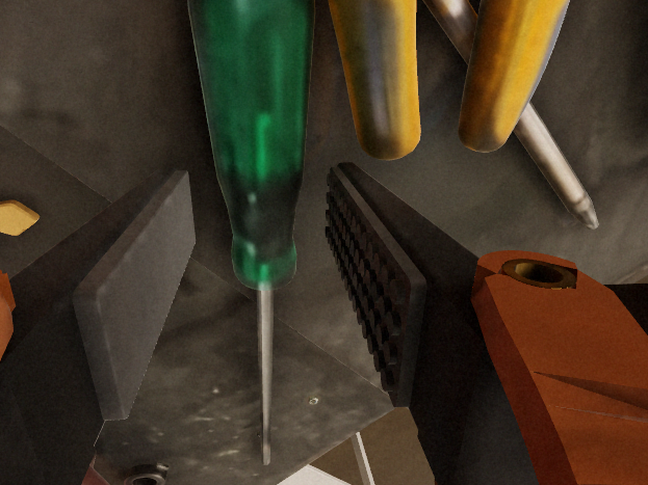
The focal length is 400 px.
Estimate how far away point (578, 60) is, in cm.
11.7
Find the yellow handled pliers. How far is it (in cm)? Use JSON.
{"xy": [388, 85], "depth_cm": 8.2}
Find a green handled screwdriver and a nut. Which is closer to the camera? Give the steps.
Green handled screwdriver: at (251, 146), depth ~ 9.9 cm
Nut: at (155, 474), depth ~ 21.3 cm
Compare the depths: 9.9 < 21.3
Closer to the camera: green handled screwdriver
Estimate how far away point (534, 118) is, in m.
0.115
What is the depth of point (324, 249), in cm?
14.4
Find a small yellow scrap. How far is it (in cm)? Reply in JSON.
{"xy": [2, 218], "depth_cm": 12.7}
